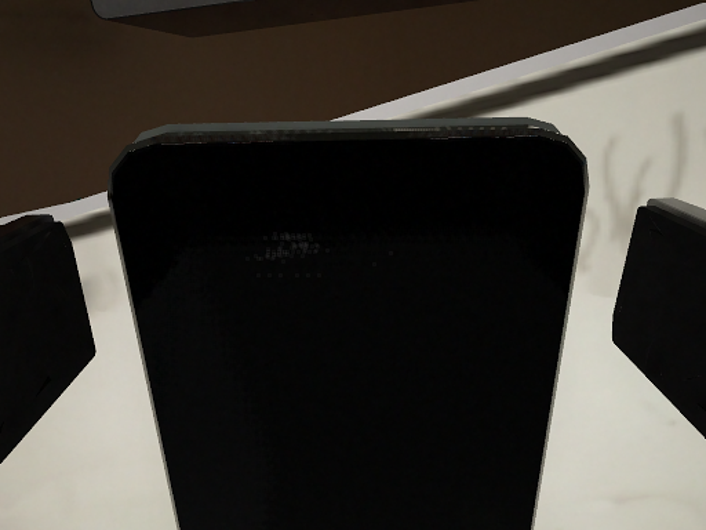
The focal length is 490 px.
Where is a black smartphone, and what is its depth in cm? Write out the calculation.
Location: (430, 275)
Opposite edges: (134, 327), (566, 327)
Size in pixels = 566 − 134 = 432 px
True size ≈ 7.3 cm
Depth = focal length × true size ÷ size in pixels = 490 × 7.3 ÷ 432 = 8.3 cm
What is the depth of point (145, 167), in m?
0.072
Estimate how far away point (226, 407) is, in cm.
8.9
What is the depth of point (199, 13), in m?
0.473
